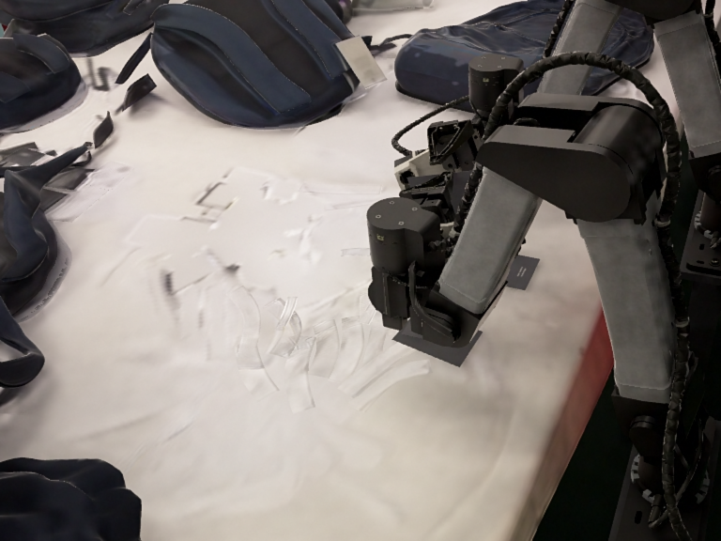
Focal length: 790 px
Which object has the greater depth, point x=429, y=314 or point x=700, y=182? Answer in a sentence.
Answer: Given point x=429, y=314 and point x=700, y=182, the farther one from the lens is point x=700, y=182.
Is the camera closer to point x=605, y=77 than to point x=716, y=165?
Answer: No
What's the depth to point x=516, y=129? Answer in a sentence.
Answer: The distance from the camera to point x=516, y=129 is 63.1 cm.
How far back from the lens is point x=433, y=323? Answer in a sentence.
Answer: The distance between the lens and point x=433, y=323 is 78.6 cm.
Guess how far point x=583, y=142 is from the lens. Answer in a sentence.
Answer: In camera coordinates, point x=583, y=142 has a depth of 59.6 cm.
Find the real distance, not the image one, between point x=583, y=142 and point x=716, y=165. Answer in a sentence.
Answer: The 3D distance between point x=583, y=142 and point x=716, y=165 comes to 52.1 cm.
